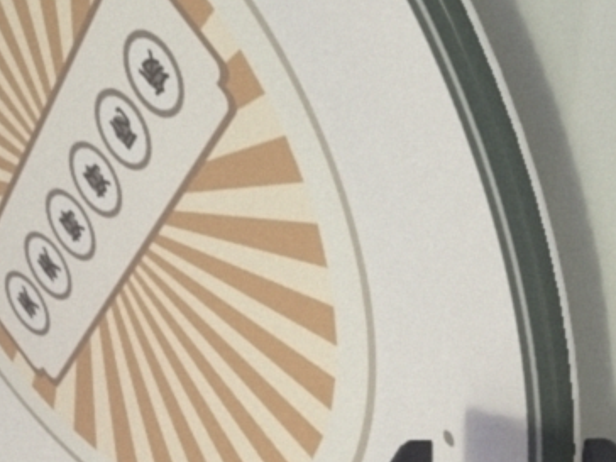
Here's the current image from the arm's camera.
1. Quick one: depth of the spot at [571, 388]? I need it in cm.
14.5 centimeters
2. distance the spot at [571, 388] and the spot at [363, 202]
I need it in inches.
1.3 inches
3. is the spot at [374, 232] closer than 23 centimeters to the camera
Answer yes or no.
yes
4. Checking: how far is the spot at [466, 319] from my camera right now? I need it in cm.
15.3 centimeters
